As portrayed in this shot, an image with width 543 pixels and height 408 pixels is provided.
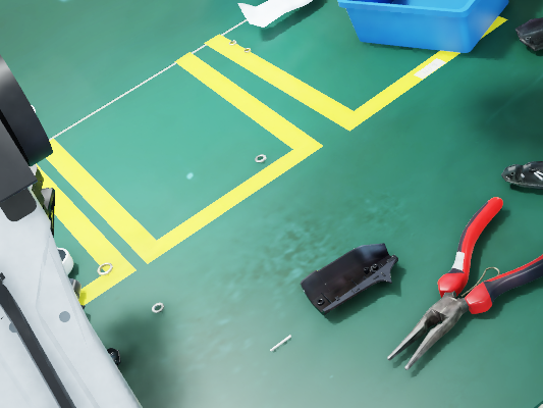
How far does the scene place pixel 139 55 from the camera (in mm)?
1138

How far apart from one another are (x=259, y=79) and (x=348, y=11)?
11.3 centimetres

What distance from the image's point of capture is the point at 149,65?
111.3cm

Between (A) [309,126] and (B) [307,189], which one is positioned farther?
(A) [309,126]

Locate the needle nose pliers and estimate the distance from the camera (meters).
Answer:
(443, 307), 0.708 meters

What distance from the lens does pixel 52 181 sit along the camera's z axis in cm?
99.7

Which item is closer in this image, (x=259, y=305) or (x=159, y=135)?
(x=259, y=305)

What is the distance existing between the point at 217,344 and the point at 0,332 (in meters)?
0.413

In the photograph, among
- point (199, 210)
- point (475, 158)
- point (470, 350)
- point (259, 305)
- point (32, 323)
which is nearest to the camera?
point (32, 323)

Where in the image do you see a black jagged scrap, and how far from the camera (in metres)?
(531, 31), 0.927 metres

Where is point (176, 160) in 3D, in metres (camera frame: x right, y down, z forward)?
(-0.091, -0.041, 0.960)

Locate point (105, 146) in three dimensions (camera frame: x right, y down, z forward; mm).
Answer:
(-169, -58, 1016)

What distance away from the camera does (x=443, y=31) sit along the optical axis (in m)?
0.944

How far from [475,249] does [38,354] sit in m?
0.466

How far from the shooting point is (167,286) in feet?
2.717

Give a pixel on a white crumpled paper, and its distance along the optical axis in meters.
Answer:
(266, 10), 1.081 meters

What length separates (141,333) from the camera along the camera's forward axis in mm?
796

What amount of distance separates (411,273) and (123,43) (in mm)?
553

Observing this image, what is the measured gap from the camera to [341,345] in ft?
2.377

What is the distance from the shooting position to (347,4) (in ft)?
3.233
